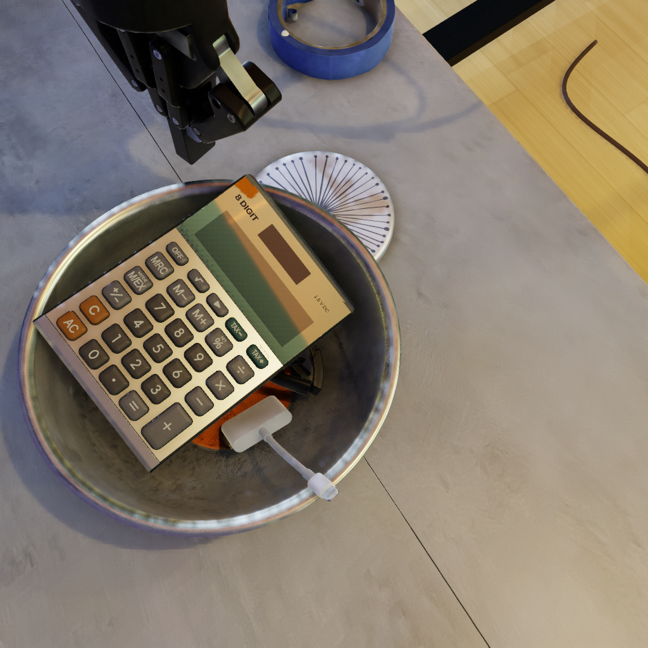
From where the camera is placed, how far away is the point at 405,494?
0.418 meters

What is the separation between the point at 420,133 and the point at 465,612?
322 mm

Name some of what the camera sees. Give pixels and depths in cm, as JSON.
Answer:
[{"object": "blue masking tape", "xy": [368, 49], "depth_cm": 52.0}, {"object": "calculator", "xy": [202, 336], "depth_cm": 39.1}, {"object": "white adapter", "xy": [243, 428], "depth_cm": 41.0}]

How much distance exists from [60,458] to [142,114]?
0.920 feet

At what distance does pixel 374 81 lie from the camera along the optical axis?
0.539 meters

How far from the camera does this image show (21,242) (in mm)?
482

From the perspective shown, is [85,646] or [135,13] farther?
[85,646]

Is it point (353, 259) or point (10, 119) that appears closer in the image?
point (353, 259)

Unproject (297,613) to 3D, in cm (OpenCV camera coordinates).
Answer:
(-1.4, 15.8, 39.2)

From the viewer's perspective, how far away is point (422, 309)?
0.465 meters

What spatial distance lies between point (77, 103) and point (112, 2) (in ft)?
0.855

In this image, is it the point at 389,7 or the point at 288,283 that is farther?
the point at 389,7

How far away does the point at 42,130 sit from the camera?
0.518 metres

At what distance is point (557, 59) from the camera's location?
1.538 m

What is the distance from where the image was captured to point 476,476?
42.2 centimetres

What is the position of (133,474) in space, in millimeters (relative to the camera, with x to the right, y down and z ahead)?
(-105, 83, 395)

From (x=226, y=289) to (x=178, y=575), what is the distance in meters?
0.161

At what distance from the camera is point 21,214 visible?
1.608 feet
